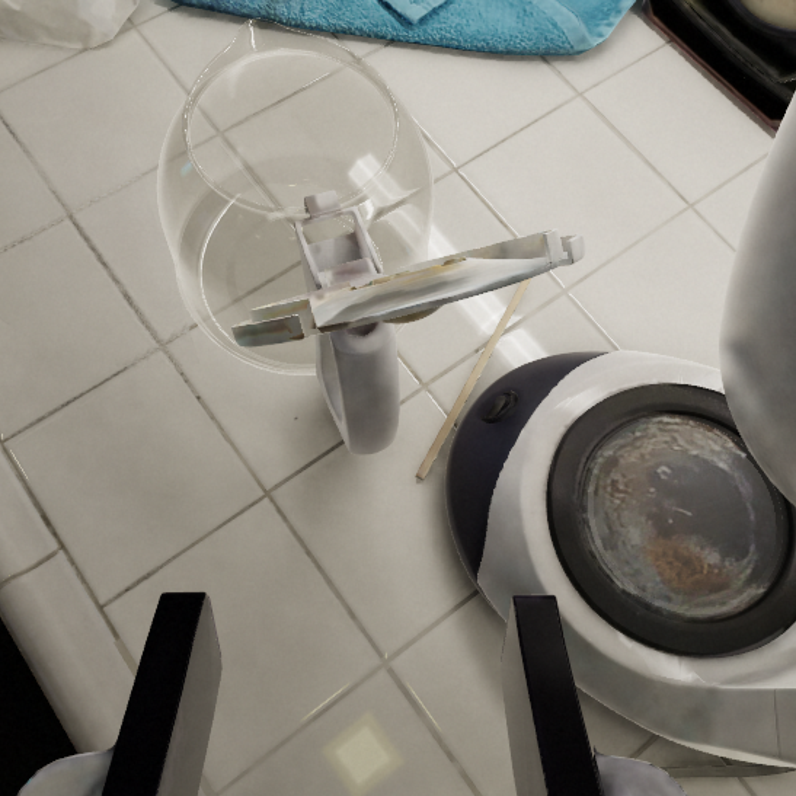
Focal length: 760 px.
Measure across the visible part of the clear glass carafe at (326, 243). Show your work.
Actual span ≈ 15.2 cm
Edge pixels: (235, 356), (419, 130)
Span in the image = √((419 − 235)² + (356 − 130)²) = 291 px
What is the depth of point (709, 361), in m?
0.462
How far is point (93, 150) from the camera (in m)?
0.494
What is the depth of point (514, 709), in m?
0.116
